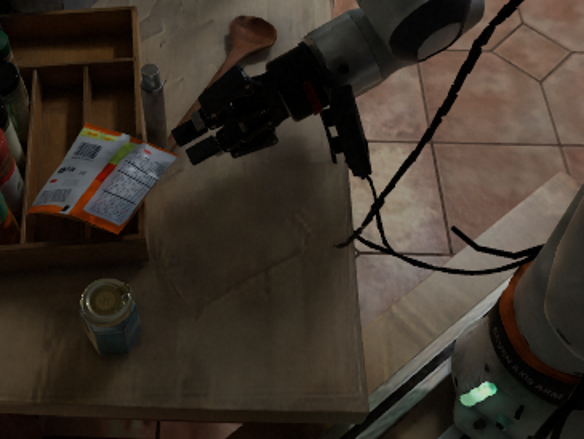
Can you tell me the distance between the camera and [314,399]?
0.736 metres

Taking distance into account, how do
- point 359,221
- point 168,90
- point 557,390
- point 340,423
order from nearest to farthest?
point 557,390 → point 340,423 → point 168,90 → point 359,221

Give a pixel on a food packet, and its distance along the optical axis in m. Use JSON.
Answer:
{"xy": [106, 161], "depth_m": 0.771}

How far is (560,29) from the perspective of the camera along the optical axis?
7.793 feet

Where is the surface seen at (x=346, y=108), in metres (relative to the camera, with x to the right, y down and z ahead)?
(0.052, -0.108, 0.696)

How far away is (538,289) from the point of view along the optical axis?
639 millimetres

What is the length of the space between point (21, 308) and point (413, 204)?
4.532 feet

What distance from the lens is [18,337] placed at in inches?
28.89

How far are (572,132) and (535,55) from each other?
0.997ft

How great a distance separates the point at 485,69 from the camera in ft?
7.405

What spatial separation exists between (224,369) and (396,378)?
0.202 metres

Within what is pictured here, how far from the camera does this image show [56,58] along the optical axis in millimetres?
924

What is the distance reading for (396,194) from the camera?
198.8 centimetres

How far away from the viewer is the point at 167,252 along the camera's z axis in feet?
2.633

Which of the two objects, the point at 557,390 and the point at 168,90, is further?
the point at 168,90

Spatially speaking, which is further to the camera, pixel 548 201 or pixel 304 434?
pixel 548 201

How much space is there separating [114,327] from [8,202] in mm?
206

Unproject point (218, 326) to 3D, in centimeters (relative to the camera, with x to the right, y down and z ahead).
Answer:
(-8.0, 11.4, 76.5)
